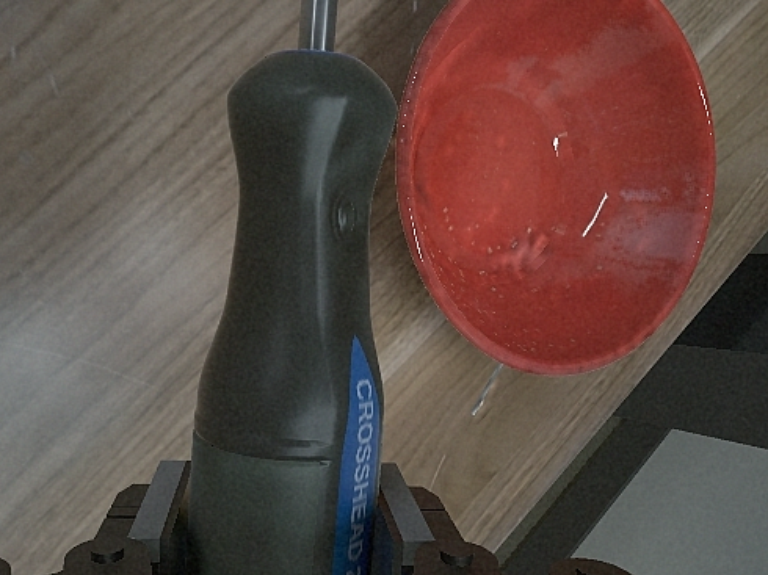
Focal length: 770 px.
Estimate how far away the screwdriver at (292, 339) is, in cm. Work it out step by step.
Physical size ~ 2.6 cm
Edge pixels: (215, 335), (374, 344)
Size in pixels = sqrt((374 - 215)**2 + (344 - 335)**2) = 159 px
Depth = focal length * physical size / size in pixels = 770 * 2.6 / 159 = 12.6 cm
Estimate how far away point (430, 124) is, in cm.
33.2
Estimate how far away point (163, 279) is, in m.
0.29
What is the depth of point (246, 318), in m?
0.12
